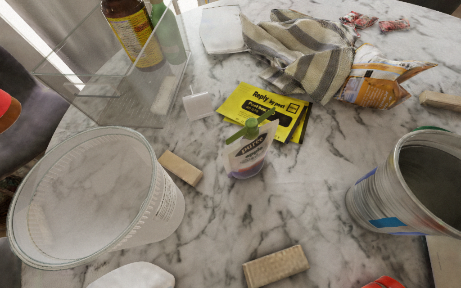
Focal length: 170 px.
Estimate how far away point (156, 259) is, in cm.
23.2
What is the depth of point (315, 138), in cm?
30.8
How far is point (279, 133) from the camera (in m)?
0.312
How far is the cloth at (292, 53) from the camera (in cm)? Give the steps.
Actual size ≈ 24.5 cm
Edge pixels: (244, 41), (351, 69)
Size in the image = √((351 − 244)² + (69 − 41)²) = 111 px
Depth = focal length × actual size / size in the image = 170 × 24.5 / 111 = 37.5 cm
